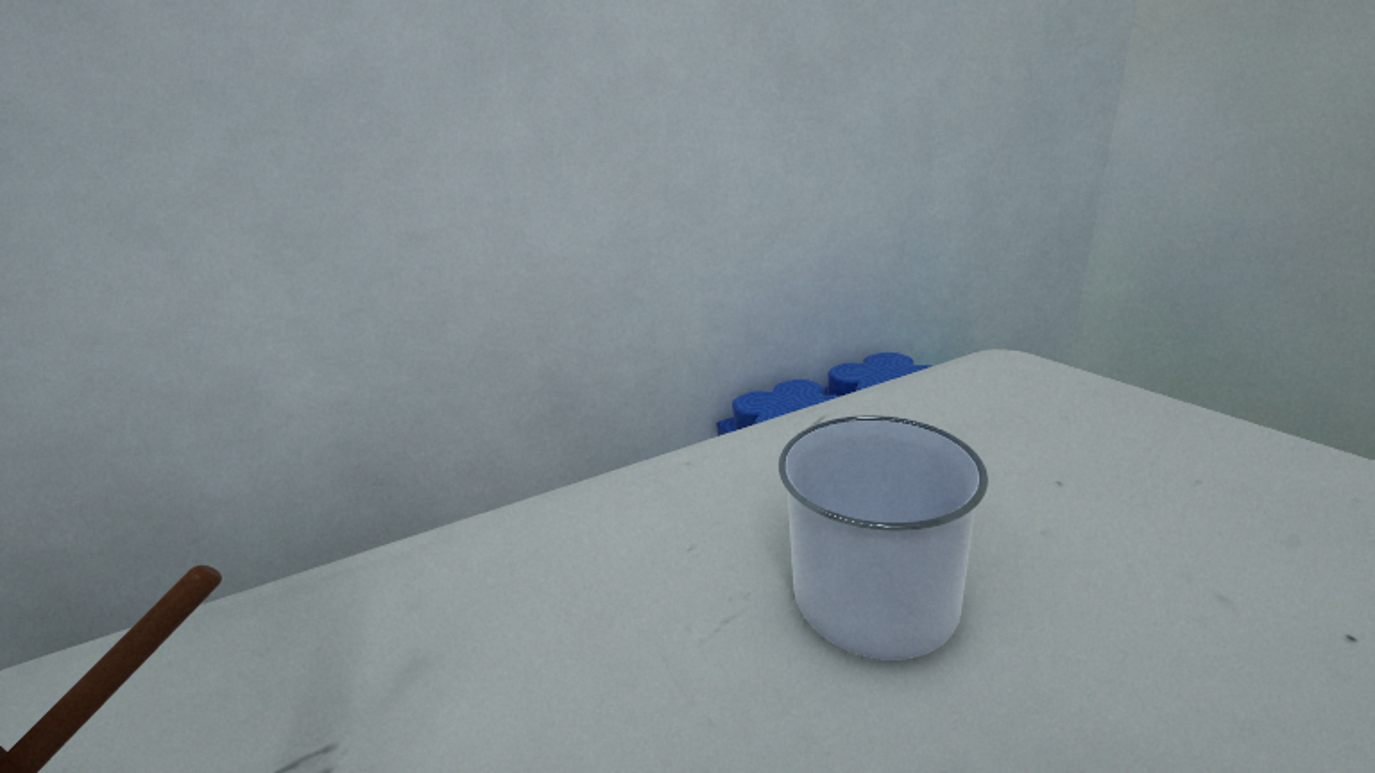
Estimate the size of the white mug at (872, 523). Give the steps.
True size ≈ 13.9 cm
Endpoints: (846, 649), (894, 417)
Apparent size = √((894 - 846)² + (649 - 417)²) = 237 px
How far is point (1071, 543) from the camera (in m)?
0.352
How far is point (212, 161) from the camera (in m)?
0.446
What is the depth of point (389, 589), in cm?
39.5
